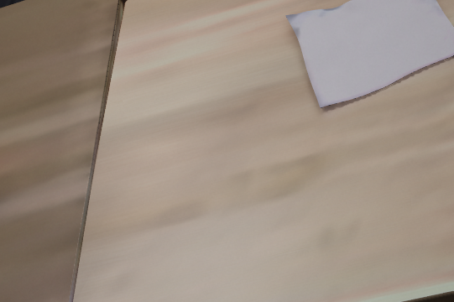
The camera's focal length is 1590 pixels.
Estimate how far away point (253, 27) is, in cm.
184.3
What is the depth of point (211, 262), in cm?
159.1
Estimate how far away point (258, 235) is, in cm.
159.1
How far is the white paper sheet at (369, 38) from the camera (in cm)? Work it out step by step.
Actual size ~ 16.0 cm
Endpoints: (304, 63), (442, 11)
Size in the image = sqrt((442 - 304)**2 + (63 - 11)**2) = 147 px
Distance = focal length * actual size / size in the image = 1590 * 16.0 / 147 = 173.1 cm
